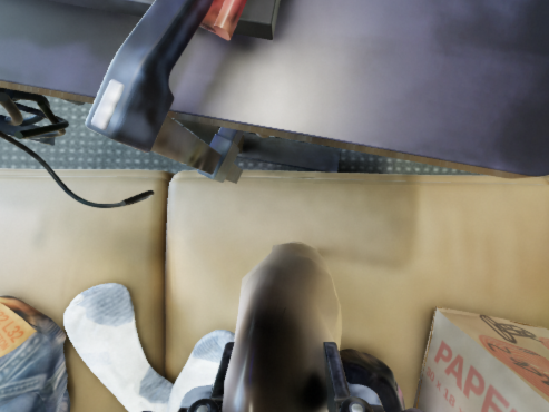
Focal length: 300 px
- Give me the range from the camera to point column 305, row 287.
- ~7.4 inches
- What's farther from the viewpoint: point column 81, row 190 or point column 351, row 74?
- Point column 81, row 190
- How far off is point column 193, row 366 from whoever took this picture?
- ~16.9 inches
